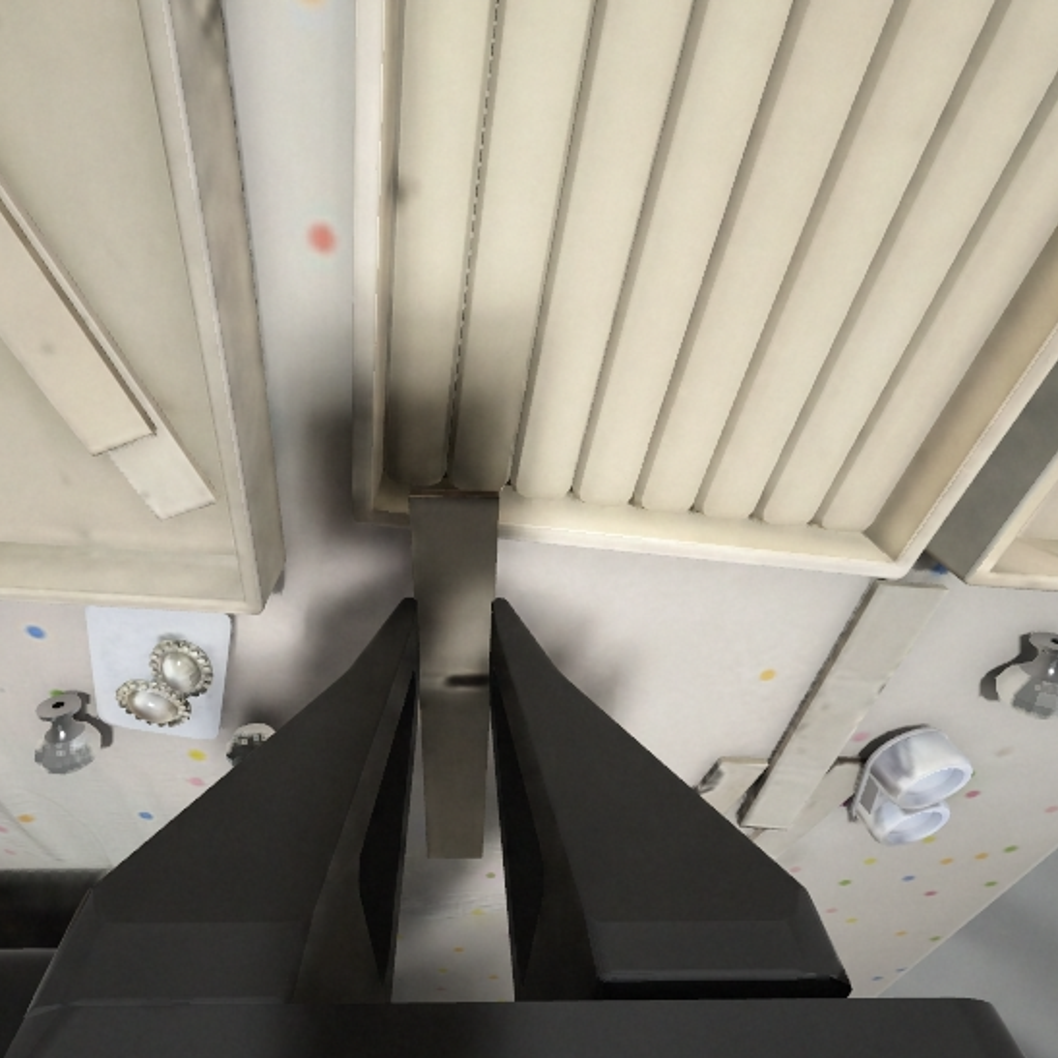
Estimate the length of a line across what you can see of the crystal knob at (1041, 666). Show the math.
Real size ≈ 2.6 cm
Endpoints: (1035, 719), (1045, 632)
Apparent size = sqrt((1045 - 1035)^2 + (719 - 632)^2) = 88 px
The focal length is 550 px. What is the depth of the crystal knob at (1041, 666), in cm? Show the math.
Depth = focal length * real size / apparent size = 550 * 2.6 / 88 = 16.2 cm
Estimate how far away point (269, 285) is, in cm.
11.7
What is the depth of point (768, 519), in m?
0.133
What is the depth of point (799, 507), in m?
0.131
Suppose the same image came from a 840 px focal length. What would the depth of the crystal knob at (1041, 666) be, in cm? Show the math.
Depth = focal length * real size / apparent size = 840 * 2.6 / 88 = 24.8 cm
